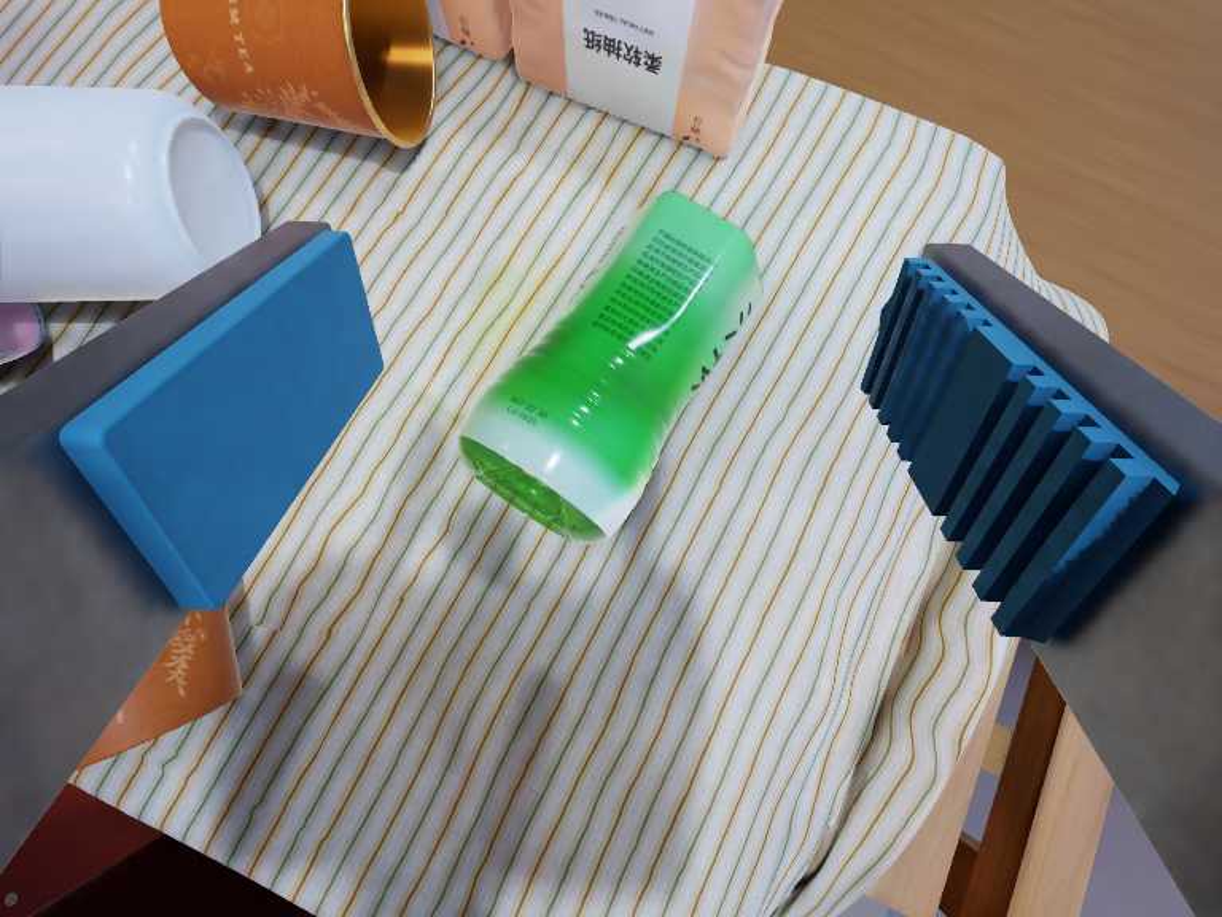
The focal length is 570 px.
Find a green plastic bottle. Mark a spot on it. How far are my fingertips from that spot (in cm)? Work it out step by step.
Where the fingertips would meet: pixel (622, 312), depth ~ 8.3 cm
Green plastic bottle: pixel (603, 360), depth ~ 18.7 cm
Forward = object depth - fingertip depth = 18.7 - 8.3 = 10.4 cm
Right of the fingertips ~ -0.4 cm
Down from the fingertips ~ -1.1 cm
Distance = sqrt(forward**2 + right**2 + down**2) = sqrt(10.4**2 + (-0.4)**2 + (-1.1)**2) = 10.5 cm
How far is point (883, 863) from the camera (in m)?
0.229
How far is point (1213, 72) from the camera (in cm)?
67.7
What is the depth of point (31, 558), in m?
0.040
